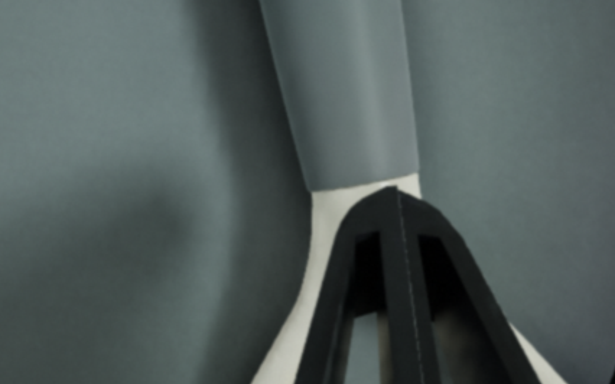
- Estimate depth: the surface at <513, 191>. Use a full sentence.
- The depth of the surface at <513, 191> is 0.166 m.
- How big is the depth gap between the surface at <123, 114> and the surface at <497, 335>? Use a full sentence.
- From the camera, the surface at <123, 114> is more distant than the surface at <497, 335> by 0.070 m.
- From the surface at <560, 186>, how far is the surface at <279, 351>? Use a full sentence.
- The distance of the surface at <560, 186> from the surface at <279, 351> is about 0.055 m.
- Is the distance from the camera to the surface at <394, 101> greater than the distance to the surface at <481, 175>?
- No.
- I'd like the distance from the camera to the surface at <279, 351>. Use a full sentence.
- The distance from the camera to the surface at <279, 351> comes out to 0.151 m.
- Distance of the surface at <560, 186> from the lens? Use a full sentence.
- The distance from the camera to the surface at <560, 186> is 0.163 m.
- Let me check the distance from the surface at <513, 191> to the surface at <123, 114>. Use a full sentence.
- The straight-line distance between the surface at <513, 191> and the surface at <123, 114> is 0.067 m.
